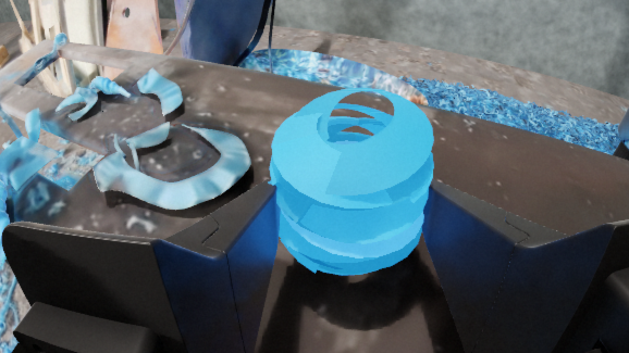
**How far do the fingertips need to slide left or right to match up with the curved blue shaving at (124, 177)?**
Approximately 9.9 cm to the left.

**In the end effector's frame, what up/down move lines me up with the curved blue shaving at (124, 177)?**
It's 1.2 cm down in the gripper's frame.

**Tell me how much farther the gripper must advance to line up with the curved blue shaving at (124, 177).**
3.6 cm more.

